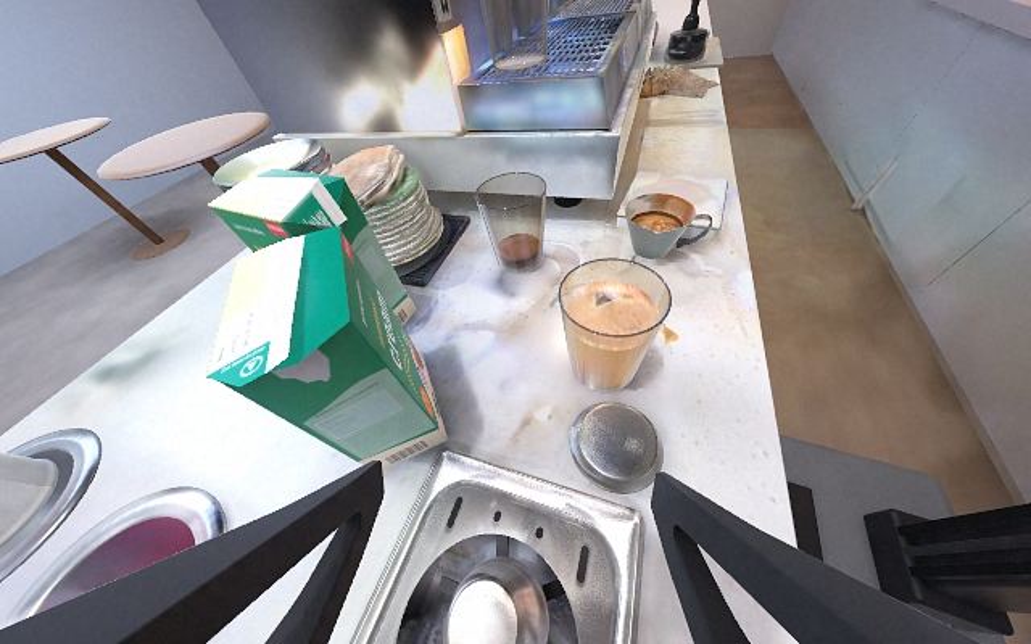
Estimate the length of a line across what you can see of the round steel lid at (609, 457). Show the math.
True span ≈ 6.5 cm
Edges: (592, 483), (640, 412)
Span in pixels = √((640 − 592)² + (483 − 412)²) = 86 px
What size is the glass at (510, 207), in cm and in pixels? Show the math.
True span ≈ 11.3 cm
Edges: (510, 172), (510, 272)
Span in pixels = 272 − 172 = 100 px
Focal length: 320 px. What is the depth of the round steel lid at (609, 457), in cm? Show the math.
Depth = focal length × true span / span in pixels = 320 × 6.5 / 86 = 24.2 cm
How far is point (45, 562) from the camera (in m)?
0.246
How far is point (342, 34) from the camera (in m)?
0.361
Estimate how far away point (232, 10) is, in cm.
37.9
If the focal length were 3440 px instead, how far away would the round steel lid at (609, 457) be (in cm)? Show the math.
Depth = focal length × true span / span in pixels = 3440 × 6.5 / 86 = 260.0 cm
